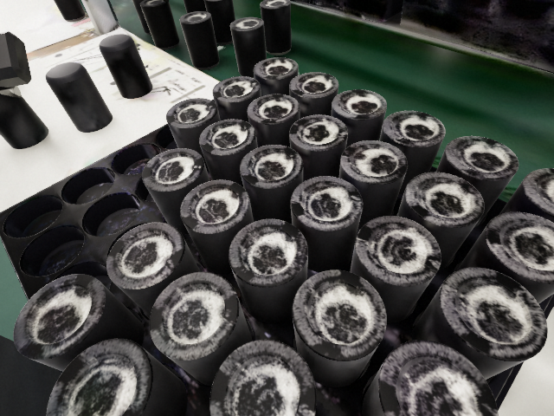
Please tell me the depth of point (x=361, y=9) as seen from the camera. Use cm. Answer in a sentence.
Relative to the camera, point (x=361, y=9) sits at a depth of 74.4 centimeters.
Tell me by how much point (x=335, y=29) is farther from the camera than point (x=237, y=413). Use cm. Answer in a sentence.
Compared with point (x=237, y=413), point (x=335, y=29) is farther from the lens by 57.6 centimeters.
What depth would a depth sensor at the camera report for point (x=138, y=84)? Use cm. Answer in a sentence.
The z-distance from the camera to point (x=138, y=84) is 57.9 centimeters.
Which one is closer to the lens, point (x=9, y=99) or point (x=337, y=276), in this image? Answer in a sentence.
Comparing point (x=9, y=99) and point (x=337, y=276), the smaller distance from the camera belongs to point (x=337, y=276).
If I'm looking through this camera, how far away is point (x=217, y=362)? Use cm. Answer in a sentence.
Point (x=217, y=362) appears at a camera distance of 21.6 centimeters.
